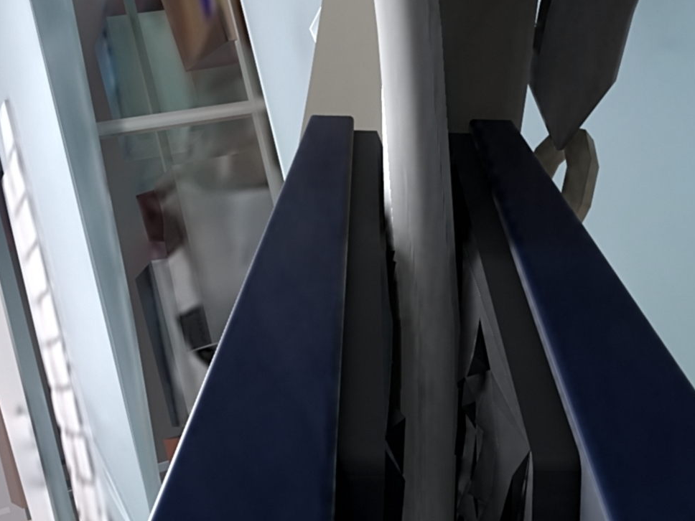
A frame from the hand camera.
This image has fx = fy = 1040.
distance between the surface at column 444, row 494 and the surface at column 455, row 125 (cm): 4
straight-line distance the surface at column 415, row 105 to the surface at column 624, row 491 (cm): 3
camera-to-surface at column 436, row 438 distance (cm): 6
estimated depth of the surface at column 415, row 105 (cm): 6
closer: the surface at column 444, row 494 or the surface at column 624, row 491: surface at column 624, row 491
